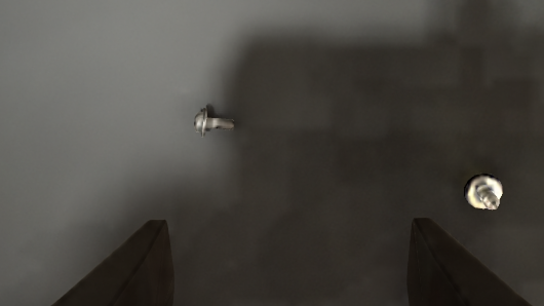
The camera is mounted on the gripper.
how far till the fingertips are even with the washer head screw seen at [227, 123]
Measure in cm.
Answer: 6.8
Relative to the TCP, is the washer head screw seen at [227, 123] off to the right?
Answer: No
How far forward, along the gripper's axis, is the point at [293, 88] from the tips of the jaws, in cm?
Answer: 7.4
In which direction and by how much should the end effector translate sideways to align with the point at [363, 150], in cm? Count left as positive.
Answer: -2.1
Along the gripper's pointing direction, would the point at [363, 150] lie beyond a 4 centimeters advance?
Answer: Yes
